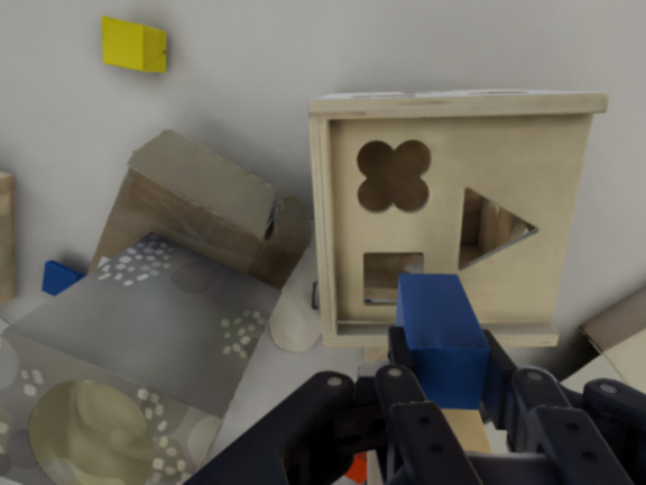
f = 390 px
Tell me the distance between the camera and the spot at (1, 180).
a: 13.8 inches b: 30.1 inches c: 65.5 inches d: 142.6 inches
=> a
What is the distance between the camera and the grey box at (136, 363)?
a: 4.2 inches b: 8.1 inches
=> b
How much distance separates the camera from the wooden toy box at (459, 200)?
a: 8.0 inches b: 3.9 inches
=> a
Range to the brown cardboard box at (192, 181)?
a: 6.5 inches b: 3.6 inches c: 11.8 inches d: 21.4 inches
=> c
